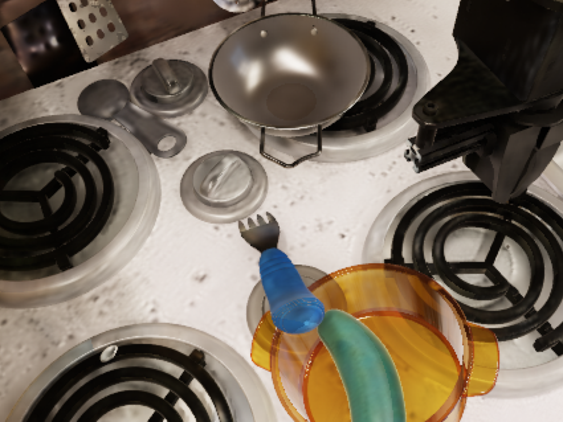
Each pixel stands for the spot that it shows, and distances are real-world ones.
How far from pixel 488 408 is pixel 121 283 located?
0.670 ft

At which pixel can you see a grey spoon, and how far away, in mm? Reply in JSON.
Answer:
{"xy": [102, 106], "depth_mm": 395}

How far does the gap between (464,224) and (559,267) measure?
53 mm

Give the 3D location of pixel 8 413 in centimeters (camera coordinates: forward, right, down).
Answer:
(29.3, -13.5, 10.1)

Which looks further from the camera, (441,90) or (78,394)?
(78,394)

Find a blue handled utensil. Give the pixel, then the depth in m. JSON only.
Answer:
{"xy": [298, 307], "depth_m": 0.235}

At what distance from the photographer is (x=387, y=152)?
373 mm

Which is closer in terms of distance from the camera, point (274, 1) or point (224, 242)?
point (224, 242)

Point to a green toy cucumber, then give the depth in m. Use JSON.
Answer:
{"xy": [366, 349], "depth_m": 0.260}

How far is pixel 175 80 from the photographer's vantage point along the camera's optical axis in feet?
1.284

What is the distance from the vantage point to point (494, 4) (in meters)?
0.200

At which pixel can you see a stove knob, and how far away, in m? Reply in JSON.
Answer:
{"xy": [229, 187], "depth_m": 0.349}

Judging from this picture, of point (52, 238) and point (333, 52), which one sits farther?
point (333, 52)

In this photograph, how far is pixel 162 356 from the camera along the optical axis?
0.943ft

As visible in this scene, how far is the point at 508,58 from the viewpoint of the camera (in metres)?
0.204

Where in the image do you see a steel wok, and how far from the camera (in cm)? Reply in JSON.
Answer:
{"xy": [272, 80], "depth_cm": 38.3}

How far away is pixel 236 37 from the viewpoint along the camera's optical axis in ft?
1.208

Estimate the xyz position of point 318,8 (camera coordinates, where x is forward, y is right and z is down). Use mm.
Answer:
(454, 29, -158)

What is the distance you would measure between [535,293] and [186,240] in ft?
0.634

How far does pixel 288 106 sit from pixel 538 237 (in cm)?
16.8

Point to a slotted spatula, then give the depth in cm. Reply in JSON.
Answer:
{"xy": [121, 29], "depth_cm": 34.4}

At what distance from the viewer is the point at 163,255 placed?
13.33 inches

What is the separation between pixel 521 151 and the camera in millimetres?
227
